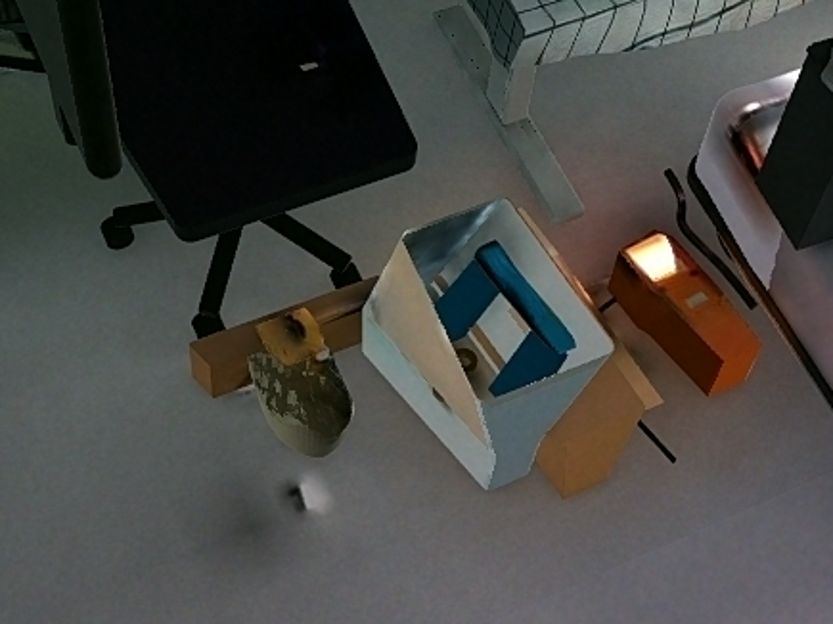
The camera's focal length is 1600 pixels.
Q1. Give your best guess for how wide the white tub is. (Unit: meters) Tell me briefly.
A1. The width of the white tub is 0.38 meters.

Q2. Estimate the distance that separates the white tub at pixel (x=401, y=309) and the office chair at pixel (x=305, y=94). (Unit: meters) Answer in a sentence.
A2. Measured point to point, the white tub at pixel (x=401, y=309) and the office chair at pixel (x=305, y=94) are 0.37 meters apart.

